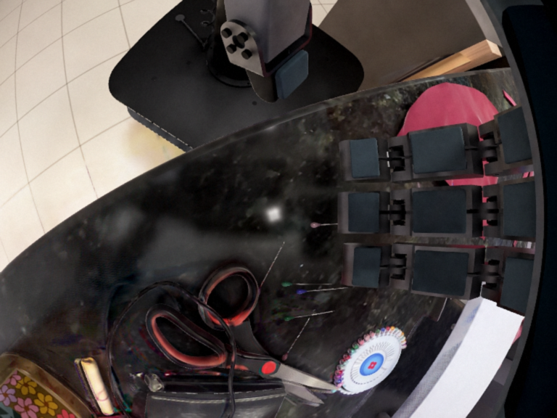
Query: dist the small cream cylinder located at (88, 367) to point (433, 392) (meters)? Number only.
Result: 0.284
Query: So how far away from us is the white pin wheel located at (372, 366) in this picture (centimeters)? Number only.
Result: 18.8
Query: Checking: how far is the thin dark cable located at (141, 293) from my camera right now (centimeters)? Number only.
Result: 13.5
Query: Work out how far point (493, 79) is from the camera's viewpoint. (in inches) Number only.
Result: 10.1
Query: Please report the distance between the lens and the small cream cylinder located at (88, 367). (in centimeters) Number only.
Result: 11.4
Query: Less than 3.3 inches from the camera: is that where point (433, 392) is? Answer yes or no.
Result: no
